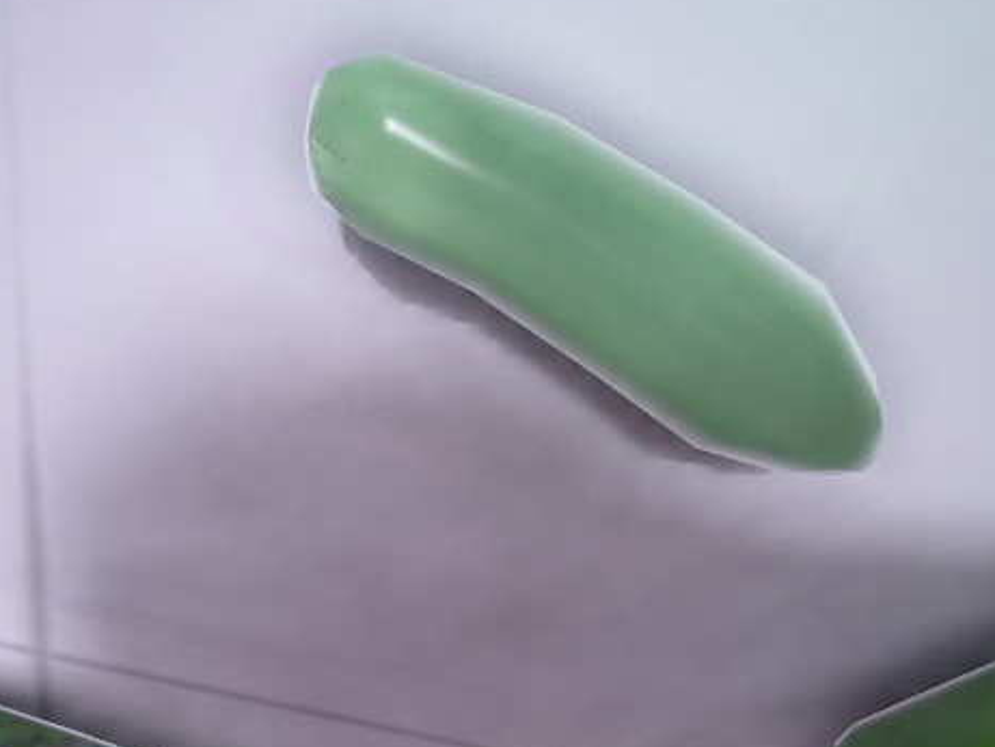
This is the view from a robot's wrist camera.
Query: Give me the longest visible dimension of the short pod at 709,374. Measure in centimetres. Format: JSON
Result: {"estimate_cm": 4.9}
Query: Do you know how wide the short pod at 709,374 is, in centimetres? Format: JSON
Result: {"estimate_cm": 1.5}
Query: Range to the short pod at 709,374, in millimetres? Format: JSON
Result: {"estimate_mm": 46}
